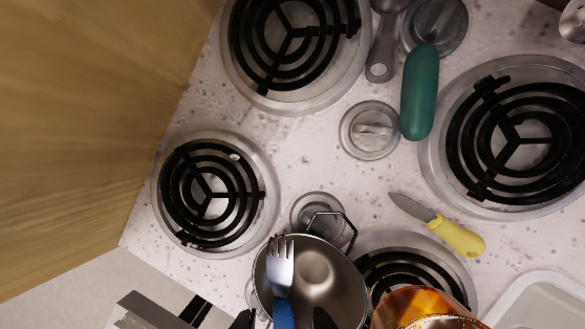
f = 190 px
**Tell me the sideways offset of the knife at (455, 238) relative to the end effector.**
right 14.0 cm

**Approach-axis distance from fingertips to the stove knob at (371, 125), please.**
around 1.2 cm

**Is the knife still farther away than 3 cm along the line the tool tip is pointing? Yes or no?**
no

